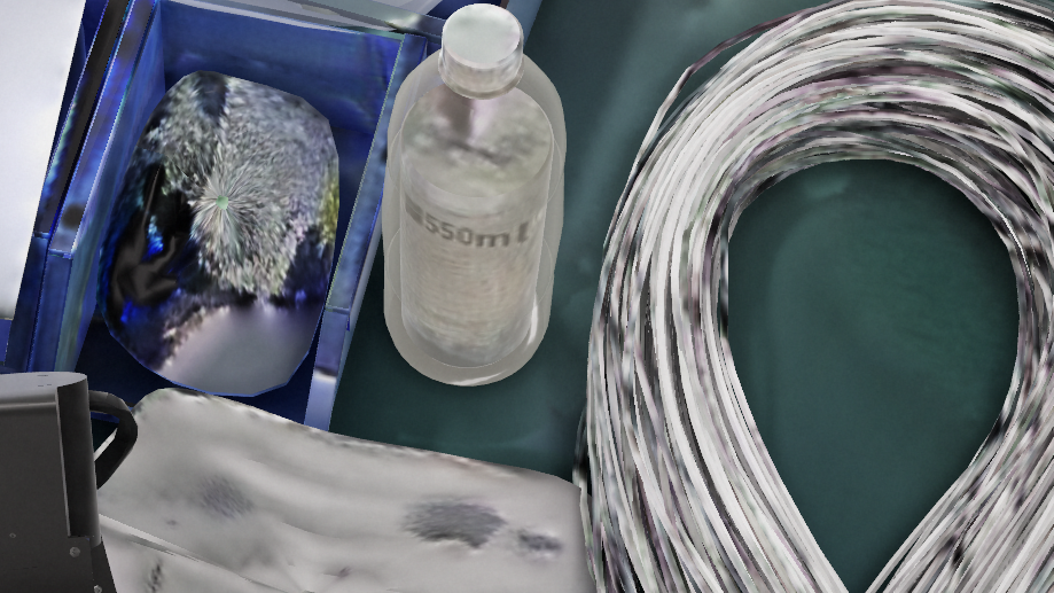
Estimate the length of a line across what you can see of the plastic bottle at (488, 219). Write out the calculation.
Real size ≈ 7.3 cm
Edges: (382, 212), (562, 224)
Size in the image = sqrt((562 - 382)^2 + (224 - 212)^2) = 180 px
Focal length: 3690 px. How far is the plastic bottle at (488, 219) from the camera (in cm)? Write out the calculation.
Distance = focal length * real size / size in the image = 3690 * 7.3 / 180 = 149.7 cm
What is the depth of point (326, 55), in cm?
157.5
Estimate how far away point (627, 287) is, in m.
1.536
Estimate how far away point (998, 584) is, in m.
1.451
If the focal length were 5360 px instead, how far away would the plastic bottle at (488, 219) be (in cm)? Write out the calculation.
Distance = focal length * real size / size in the image = 5360 * 7.3 / 180 = 217.4 cm
